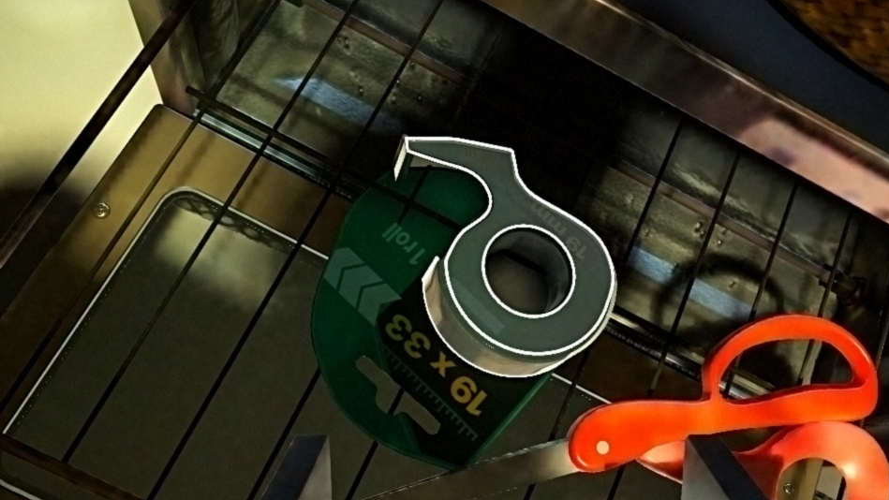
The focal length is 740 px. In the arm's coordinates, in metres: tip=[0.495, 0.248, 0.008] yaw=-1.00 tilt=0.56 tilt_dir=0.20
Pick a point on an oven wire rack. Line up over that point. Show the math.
Oven wire rack: at (37, 461)
Going straight down, the gripper lands at: (449, 467)
Gap right in the picture ~ -0.124 m
Gap up in the picture ~ 0.000 m
Picture right, in the arm's axes = (cos(yaw), sin(yaw)) = (cos(-1.00), sin(-1.00)) = (0.540, -0.841)
Picture up, in the arm's axes = (-sin(yaw), cos(yaw)) = (0.841, 0.540)
Move = gap right * picture right + gap up * picture up = -0.124 * (0.540, -0.841) + 0.000 * (0.841, 0.540) = (-0.067, 0.104) m
Goal = tip + move = (0.495, 0.248) + (-0.067, 0.104) = (0.428, 0.352) m
Distance to move = sqrt((-0.067)**2 + 0.104**2) = 0.124 m
Already lined up (within 0.02 m)? 0.124 >= 0.02, so no
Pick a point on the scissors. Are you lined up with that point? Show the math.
Scissors: at (811, 426)
Going straight down, the gripper lands at: (449, 467)
Gap right in the picture ~ 0.129 m
Gap up in the picture ~ 0.014 m
Picture right, in the arm's axes = (cos(yaw), sin(yaw)) = (cos(-1.00), sin(-1.00)) = (0.540, -0.841)
Picture up, in the arm's axes = (-sin(yaw), cos(yaw)) = (0.841, 0.540)
Move = gap right * picture right + gap up * picture up = 0.129 * (0.540, -0.841) + 0.014 * (0.841, 0.540) = (0.081, -0.101) m
Goal = tip + move = (0.495, 0.248) + (0.081, -0.101) = (0.576, 0.147) m
Distance to move = sqrt(0.081**2 + (-0.101)**2) = 0.129 m
Lined up (within 0.02 m)? 0.129 >= 0.02, so no
